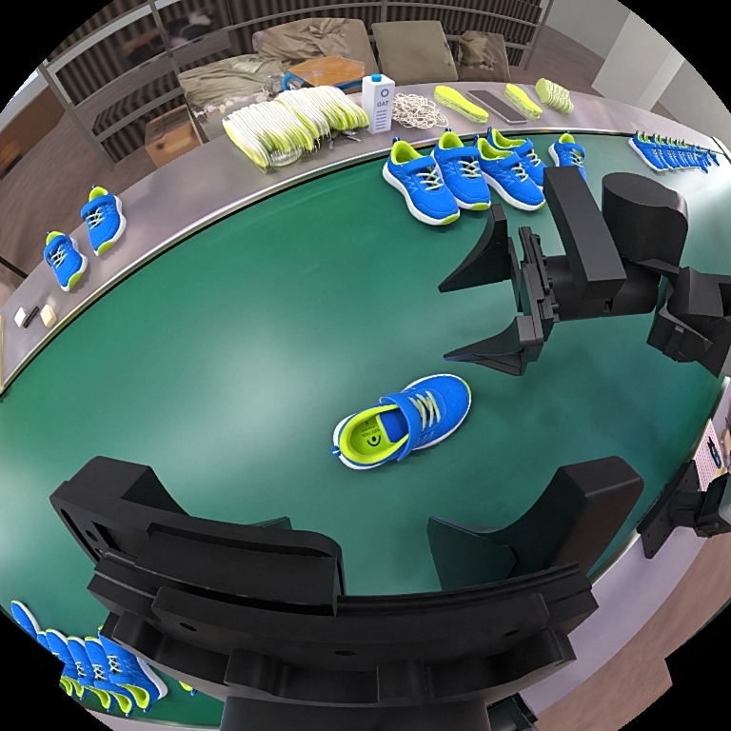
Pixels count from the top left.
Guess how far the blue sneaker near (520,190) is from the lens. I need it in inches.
16.5 in
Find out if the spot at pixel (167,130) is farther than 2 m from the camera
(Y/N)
N
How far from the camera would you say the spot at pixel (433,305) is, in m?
0.399 m
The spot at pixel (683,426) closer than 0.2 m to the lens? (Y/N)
N
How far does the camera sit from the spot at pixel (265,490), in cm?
33.6 cm
